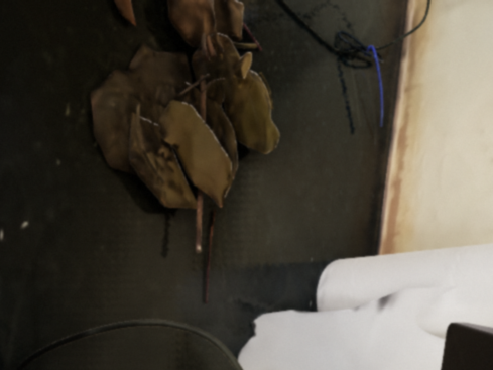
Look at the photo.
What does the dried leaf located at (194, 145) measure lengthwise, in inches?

Roughly 3.0 in

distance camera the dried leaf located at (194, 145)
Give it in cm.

Roughly 46.6 cm

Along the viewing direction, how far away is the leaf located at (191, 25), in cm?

Roughly 48.5 cm

